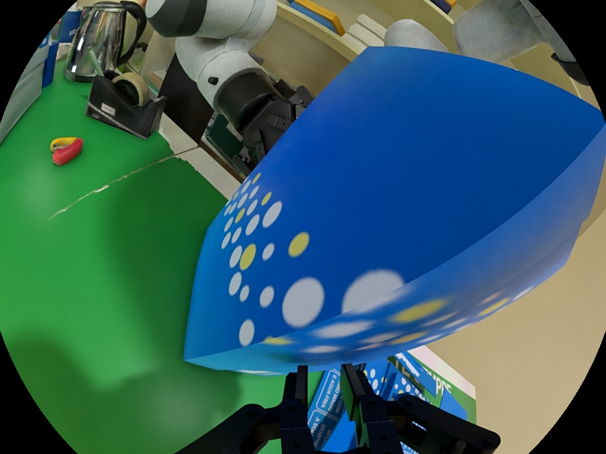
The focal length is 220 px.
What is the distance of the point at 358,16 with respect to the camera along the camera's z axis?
2.218ft

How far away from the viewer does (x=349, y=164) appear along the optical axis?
82 millimetres

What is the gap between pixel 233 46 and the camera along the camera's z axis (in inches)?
8.56

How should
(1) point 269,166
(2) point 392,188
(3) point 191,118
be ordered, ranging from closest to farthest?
(2) point 392,188 → (1) point 269,166 → (3) point 191,118

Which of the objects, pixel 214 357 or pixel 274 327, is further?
pixel 214 357

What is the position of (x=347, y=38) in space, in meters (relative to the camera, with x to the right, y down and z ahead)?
(0.211, -0.891, 0.757)

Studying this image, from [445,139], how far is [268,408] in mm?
133

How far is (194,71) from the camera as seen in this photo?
0.231m

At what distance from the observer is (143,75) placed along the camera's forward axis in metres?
1.077

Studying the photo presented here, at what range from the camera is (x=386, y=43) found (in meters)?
0.315

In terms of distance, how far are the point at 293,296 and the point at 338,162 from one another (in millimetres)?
57

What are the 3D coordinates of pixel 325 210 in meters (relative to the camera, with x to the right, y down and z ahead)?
(0.008, -0.006, 0.082)

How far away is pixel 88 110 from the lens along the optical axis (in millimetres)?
228

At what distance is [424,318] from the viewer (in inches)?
2.52

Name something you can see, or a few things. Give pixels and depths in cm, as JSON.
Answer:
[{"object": "blue shoebox", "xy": [428, 138], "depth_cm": 5.3}, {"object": "black tape dispenser", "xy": [104, 101], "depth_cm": 23.2}]

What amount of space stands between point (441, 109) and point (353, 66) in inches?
5.12

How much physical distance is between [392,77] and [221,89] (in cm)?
22.3
